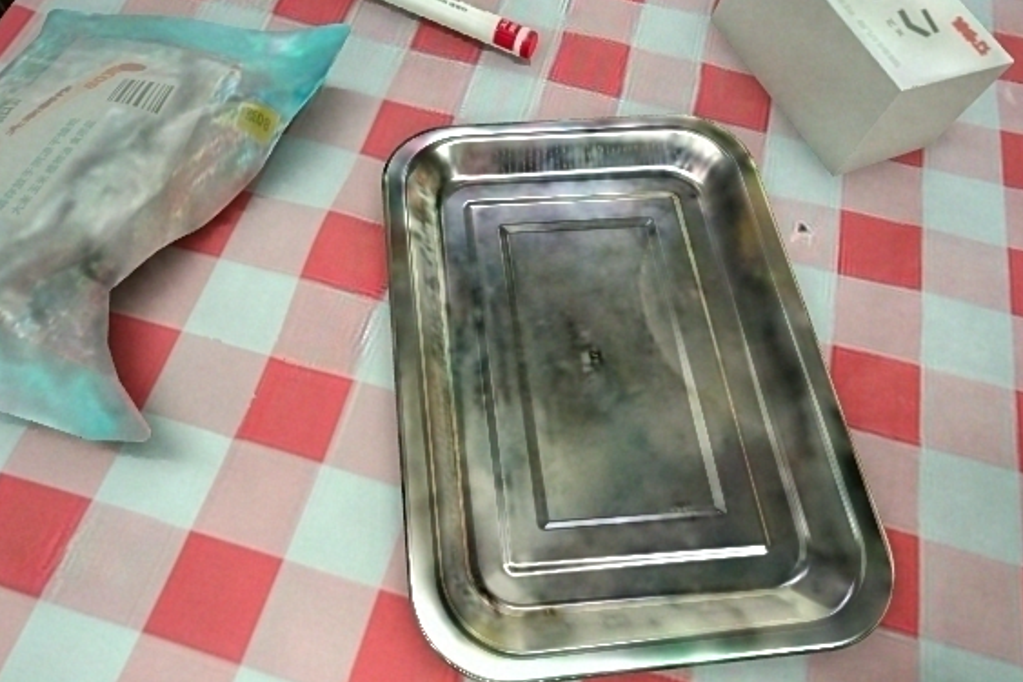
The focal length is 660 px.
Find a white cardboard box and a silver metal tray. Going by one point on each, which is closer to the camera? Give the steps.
White cardboard box: at (900, 37), depth ≈ 30.2 cm
Silver metal tray: at (649, 510), depth ≈ 26.5 cm
Comparison: 26.5 < 30.2
Answer: silver metal tray
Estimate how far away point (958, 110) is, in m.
0.32
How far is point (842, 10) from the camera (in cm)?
30.8
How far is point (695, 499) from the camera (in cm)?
26.7
